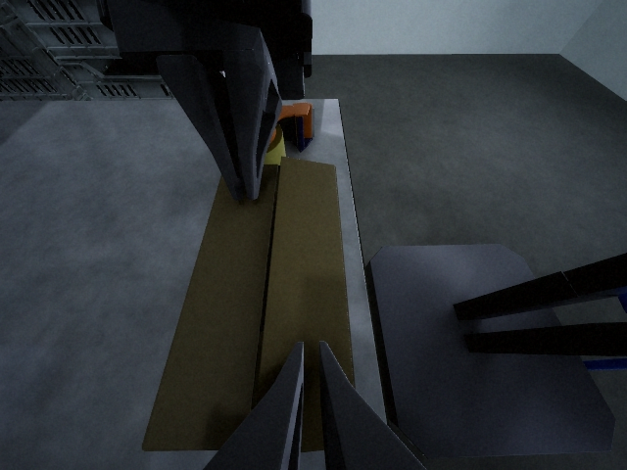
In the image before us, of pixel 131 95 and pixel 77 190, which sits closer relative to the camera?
pixel 77 190

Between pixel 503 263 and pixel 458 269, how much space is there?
184mm

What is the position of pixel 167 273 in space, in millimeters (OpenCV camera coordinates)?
(-178, 47, 247)

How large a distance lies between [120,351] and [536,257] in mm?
1613

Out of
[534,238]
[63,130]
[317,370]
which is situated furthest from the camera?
[534,238]

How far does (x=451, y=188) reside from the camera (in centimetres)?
129.6

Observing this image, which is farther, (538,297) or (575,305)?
(575,305)

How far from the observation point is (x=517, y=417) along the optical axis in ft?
1.833

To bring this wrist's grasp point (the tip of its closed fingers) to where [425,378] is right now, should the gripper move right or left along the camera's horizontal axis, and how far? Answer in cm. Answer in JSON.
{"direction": "right", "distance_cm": 33.3}

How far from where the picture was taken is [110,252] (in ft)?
0.856

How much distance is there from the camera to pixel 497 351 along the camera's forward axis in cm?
53.9

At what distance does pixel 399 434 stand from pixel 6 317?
1025 mm

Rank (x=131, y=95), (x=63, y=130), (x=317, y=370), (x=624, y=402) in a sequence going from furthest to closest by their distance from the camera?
(x=624, y=402) → (x=131, y=95) → (x=63, y=130) → (x=317, y=370)

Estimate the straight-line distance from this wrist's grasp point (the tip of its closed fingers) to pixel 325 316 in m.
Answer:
0.020

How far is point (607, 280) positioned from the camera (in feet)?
1.109

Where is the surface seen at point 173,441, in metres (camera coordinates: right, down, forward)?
(-0.061, 0.091, 0.089)

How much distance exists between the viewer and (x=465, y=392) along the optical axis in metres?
0.585

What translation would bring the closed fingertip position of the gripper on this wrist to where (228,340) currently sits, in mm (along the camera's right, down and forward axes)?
(-44, 0, 10)

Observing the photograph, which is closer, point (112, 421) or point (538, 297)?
point (112, 421)

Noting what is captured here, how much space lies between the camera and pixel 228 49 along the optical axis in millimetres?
97

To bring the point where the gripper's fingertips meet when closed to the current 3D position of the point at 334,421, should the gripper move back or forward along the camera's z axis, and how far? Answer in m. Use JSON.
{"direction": "back", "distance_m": 0.049}

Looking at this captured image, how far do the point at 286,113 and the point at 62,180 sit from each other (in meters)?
0.370

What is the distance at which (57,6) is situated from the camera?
0.449m

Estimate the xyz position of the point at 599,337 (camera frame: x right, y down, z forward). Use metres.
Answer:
(0.489, 0.175, 0.348)

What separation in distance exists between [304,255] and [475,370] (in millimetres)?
796

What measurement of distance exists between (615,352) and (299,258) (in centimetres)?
57.0

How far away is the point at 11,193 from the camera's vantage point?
0.308 metres
